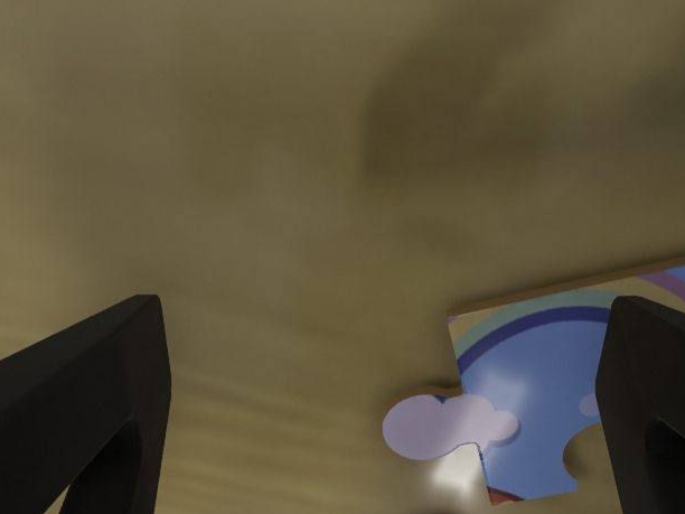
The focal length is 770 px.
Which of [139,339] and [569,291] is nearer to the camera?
[139,339]

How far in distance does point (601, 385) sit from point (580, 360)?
3.3 cm

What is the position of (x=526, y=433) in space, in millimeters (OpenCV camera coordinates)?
(31, 30, 131)

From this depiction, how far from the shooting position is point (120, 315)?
0.076 metres

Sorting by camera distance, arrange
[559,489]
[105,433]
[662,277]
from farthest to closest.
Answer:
[559,489] > [662,277] > [105,433]

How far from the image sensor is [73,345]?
65 mm

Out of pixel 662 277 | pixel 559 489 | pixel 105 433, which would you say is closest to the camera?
pixel 105 433

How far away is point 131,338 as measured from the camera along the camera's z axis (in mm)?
75

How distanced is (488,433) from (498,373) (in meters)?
0.013

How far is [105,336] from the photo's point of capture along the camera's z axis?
0.068 metres

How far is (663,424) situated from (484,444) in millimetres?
56

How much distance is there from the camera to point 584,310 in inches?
4.69

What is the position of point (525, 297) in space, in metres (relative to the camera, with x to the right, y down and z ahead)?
(0.028, 0.006, 0.119)

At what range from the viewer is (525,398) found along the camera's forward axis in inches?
5.01

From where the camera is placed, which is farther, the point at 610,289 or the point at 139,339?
the point at 610,289

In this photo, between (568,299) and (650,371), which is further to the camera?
(568,299)

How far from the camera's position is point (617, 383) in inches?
3.42

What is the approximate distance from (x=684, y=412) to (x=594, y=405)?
6.0 centimetres

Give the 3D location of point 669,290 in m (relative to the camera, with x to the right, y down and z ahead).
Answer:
(0.050, 0.005, 0.117)

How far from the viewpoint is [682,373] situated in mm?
71

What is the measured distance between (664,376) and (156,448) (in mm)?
54

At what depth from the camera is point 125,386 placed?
73 mm
